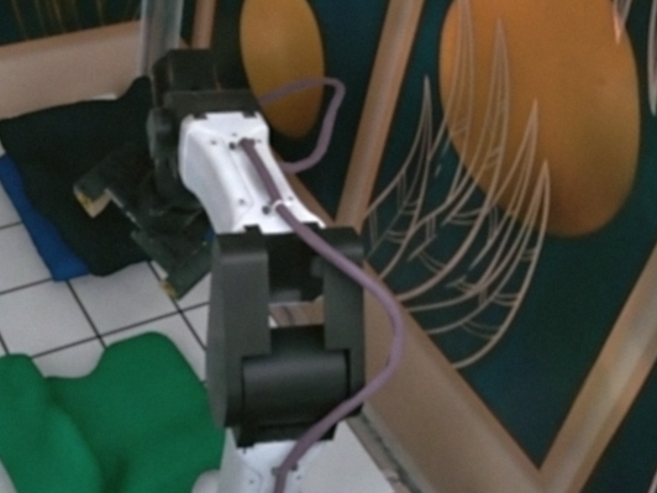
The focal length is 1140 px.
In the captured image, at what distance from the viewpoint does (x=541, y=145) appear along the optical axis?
94.6cm

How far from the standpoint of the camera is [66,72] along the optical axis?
146.1 centimetres

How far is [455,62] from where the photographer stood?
101.1 centimetres

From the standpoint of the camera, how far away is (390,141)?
3.687 ft

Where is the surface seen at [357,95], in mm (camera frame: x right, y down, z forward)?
(27, -151, 1153)

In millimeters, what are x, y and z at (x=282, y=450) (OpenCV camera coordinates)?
(-31, 133, 743)

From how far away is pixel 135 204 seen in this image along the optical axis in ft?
3.316

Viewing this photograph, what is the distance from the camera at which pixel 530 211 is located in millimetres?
978

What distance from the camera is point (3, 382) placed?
1.048m

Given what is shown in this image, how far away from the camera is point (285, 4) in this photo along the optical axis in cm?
122.5

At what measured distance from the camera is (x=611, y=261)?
91.4 cm

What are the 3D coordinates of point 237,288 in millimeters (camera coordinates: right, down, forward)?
(-55, 25, 685)
